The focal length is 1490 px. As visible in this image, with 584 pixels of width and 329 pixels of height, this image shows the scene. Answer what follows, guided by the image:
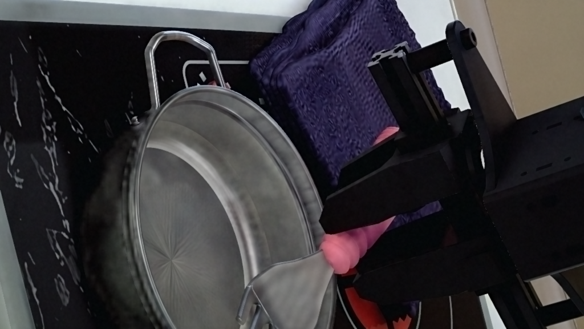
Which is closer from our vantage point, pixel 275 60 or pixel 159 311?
pixel 159 311

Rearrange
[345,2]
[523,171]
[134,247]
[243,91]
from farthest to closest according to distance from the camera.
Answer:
[345,2] → [243,91] → [134,247] → [523,171]

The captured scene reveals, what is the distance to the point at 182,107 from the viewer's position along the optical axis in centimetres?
46.6

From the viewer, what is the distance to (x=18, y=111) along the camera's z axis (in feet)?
1.43

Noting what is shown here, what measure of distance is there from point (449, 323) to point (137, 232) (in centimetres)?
22.5

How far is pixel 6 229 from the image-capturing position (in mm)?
419

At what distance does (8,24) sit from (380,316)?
19.8 centimetres

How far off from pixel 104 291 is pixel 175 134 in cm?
7.5

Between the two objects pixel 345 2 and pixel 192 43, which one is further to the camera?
pixel 345 2

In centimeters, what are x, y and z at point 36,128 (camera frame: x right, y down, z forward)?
(-7.6, -1.1, 44.1)

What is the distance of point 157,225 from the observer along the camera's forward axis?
1.547ft

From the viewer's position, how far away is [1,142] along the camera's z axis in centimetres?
42.7

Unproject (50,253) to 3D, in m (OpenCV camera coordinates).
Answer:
(-0.070, 0.026, 0.431)

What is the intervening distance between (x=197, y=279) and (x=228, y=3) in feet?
0.39

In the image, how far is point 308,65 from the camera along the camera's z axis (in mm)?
546

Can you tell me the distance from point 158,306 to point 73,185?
5.4 centimetres

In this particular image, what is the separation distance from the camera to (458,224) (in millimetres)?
432

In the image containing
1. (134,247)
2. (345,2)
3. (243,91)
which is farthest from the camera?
(345,2)

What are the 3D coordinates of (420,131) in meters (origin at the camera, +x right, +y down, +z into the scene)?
(0.036, -0.009, 0.420)

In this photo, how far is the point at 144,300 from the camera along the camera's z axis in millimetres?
420

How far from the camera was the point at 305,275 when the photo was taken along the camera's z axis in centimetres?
43.0

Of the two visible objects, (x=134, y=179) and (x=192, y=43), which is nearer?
(x=134, y=179)

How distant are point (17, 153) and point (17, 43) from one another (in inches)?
1.40
